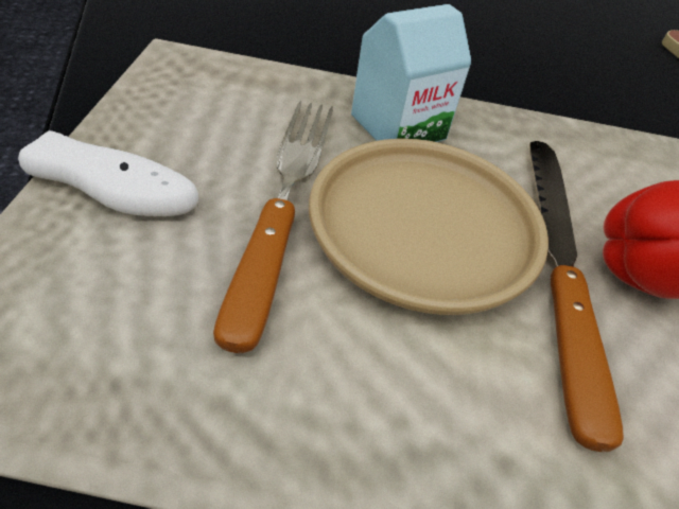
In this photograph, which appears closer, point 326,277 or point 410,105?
point 326,277

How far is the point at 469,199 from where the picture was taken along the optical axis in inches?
11.59

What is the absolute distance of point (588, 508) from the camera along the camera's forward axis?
0.193 metres

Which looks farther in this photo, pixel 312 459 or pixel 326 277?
pixel 326 277

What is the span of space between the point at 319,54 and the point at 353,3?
10.5 centimetres

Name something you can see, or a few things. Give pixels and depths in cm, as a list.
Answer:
- knife (576, 310): 24.3 cm
- beige round plate (415, 224): 27.7 cm
- light blue box (389, 85): 29.8 cm
- white toy (141, 177): 26.1 cm
- fork (258, 283): 23.2 cm

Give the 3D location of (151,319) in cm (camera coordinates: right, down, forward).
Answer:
(-8.1, 2.8, 22.6)

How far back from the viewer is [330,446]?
197 mm

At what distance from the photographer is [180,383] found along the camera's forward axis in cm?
20.8

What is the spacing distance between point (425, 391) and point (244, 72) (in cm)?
26.0

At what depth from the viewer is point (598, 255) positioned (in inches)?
11.21

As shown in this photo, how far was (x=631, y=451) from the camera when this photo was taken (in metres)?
0.210

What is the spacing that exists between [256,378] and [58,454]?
7.4 centimetres

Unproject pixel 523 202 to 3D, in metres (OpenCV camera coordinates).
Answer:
(0.101, -0.029, 0.287)

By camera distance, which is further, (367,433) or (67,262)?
(67,262)

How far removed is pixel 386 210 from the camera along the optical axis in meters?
0.281

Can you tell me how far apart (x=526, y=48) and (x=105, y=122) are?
0.348 m

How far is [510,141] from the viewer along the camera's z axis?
348 mm
